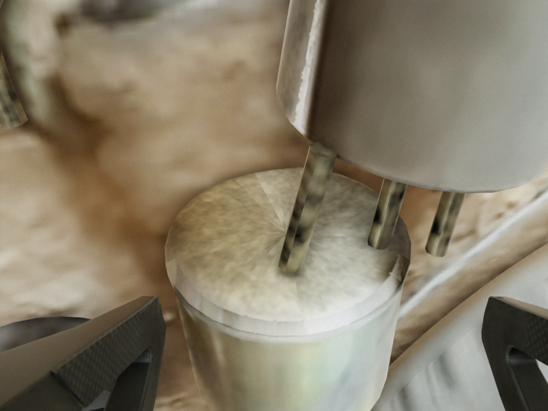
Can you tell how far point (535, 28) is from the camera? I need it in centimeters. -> About 7.2 centimeters.
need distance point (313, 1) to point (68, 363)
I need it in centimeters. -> I get 7.0 centimeters.
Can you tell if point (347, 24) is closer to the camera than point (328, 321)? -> yes
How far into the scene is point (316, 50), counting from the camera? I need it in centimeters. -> 8.8 centimeters from the camera.
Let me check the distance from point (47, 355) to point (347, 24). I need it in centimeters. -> Roughly 7.1 centimeters in a straight line.
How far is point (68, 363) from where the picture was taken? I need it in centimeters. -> Somewhere near 7.6 centimeters.
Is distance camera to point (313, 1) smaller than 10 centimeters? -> yes
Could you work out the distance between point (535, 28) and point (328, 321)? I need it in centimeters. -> Best guess: 6.3 centimeters.
